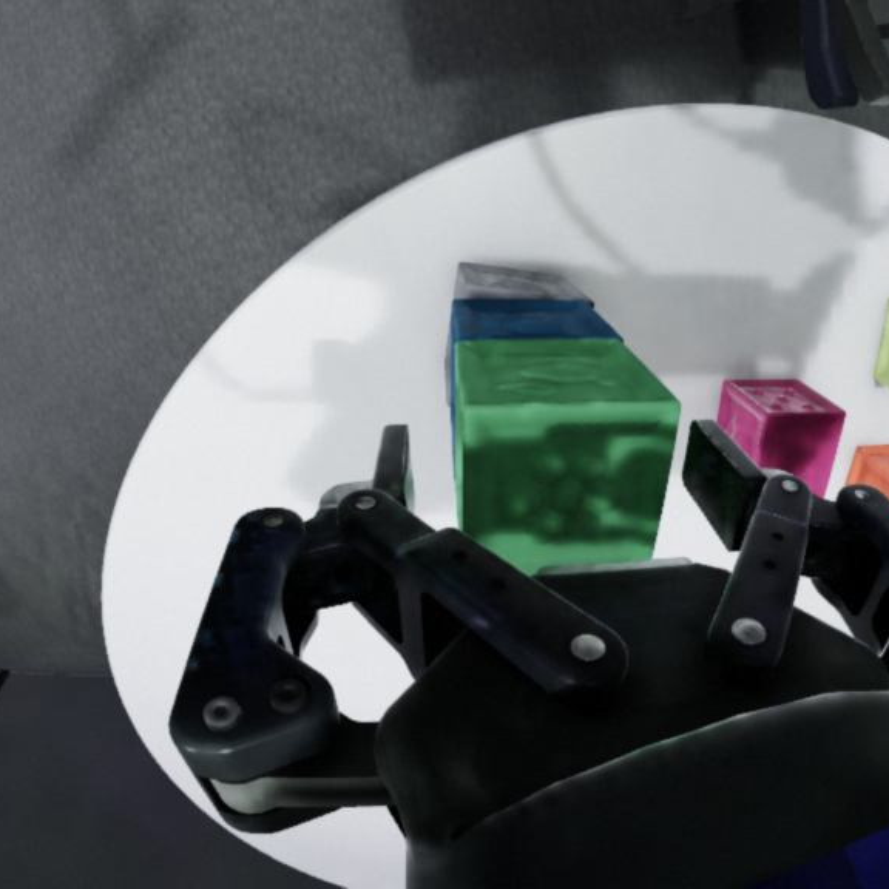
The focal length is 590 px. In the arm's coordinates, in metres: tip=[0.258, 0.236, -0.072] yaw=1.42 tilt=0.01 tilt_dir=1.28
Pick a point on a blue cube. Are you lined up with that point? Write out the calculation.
Blue cube: at (551, 321)
Going straight down, the gripper lands at: (536, 407)
Offset right in the picture ≈ 0.008 m
Offset up in the picture ≈ 0.022 m
Picture right, in the arm's axes = (cos(yaw), sin(yaw)) = (cos(1.42), sin(1.42)) = (0.150, 0.989)
Picture up, in the arm's axes = (-sin(yaw), cos(yaw)) = (-0.989, 0.150)
Move = offset right × picture right + offset up × picture up = 0.008 × (0.150, 0.989) + 0.022 × (-0.989, 0.150) = (-0.021, 0.011) m
Target = tip + move = (0.258, 0.236) + (-0.021, 0.011) = (0.237, 0.247) m
Length of the move = √((-0.021)² + 0.011²) = 0.024 m
Lined up (within 0.02 m)? 0.024 ≥ 0.02, so no
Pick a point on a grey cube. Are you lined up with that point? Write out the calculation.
Grey cube: at (491, 280)
Going straight down, the gripper lands at: (536, 407)
Offset right in the picture ≈ -0.008 m
Offset up in the picture ≈ 0.026 m
Picture right, in the arm's axes = (cos(yaw), sin(yaw)) = (cos(1.42), sin(1.42)) = (0.150, 0.989)
Picture up, in the arm's axes = (-sin(yaw), cos(yaw)) = (-0.989, 0.150)
Move = offset right × picture right + offset up × picture up = -0.008 × (0.150, 0.989) + 0.026 × (-0.989, 0.150) = (-0.027, -0.004) m
Target = tip + move = (0.258, 0.236) + (-0.027, -0.004) = (0.231, 0.232) m
Length of the move = √((-0.027)² + (-0.004)²) = 0.027 m
Lined up (within 0.02 m)? 0.027 ≥ 0.02, so no
